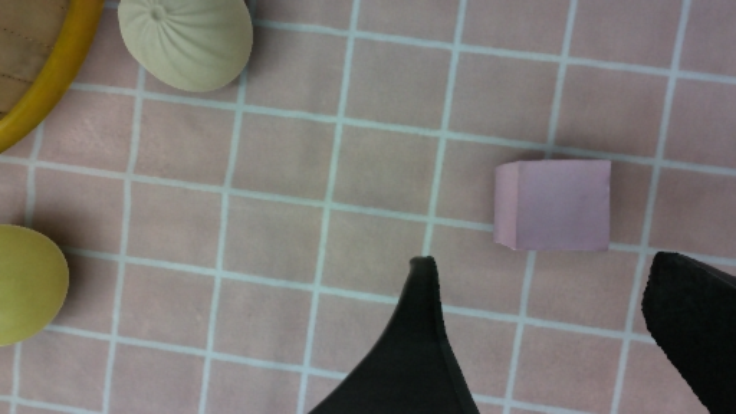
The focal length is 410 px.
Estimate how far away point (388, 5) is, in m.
0.186
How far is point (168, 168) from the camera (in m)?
0.193
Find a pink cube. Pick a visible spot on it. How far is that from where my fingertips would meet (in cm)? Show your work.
Where the fingertips would meet: at (537, 276), depth ≈ 11.9 cm
Pink cube: at (575, 219), depth ≈ 15.1 cm
Forward = object depth - fingertip depth = 15.1 - 11.9 = 3.2 cm
Right of the fingertips ≈ 2.7 cm
Down from the fingertips ≈ -1.6 cm
Total distance = √(forward² + right² + down²) = √(3.2² + 2.7² + (-1.6)²) = 4.5 cm
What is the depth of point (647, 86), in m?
0.181
